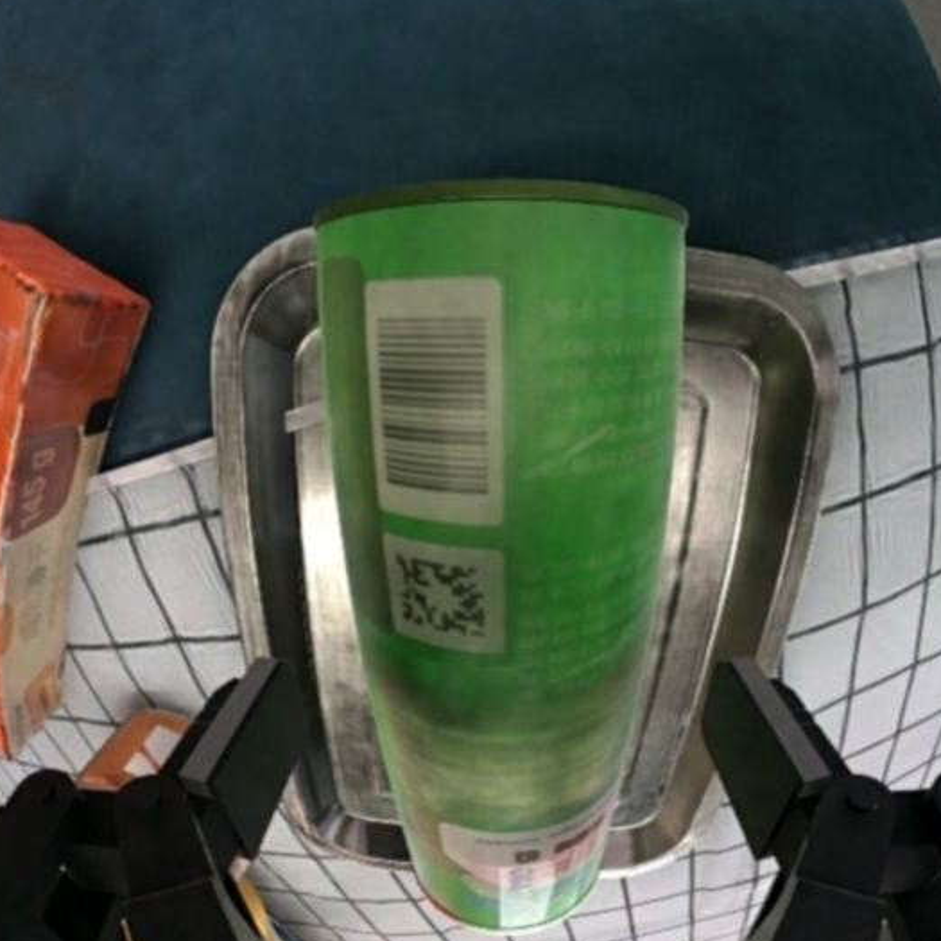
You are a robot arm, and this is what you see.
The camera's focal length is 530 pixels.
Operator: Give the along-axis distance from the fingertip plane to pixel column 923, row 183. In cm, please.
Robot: Roughly 6.6 cm
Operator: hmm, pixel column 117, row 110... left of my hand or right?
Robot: Left
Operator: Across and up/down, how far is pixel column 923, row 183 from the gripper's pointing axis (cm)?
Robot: Right by 15.8 cm, up by 13.6 cm
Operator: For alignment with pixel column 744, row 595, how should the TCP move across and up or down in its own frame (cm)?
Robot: Right by 7.9 cm, down by 1.1 cm
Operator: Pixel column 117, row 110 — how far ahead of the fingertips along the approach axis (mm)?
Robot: Roughly 66 mm
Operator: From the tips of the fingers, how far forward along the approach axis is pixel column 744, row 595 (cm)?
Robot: Roughly 5.2 cm
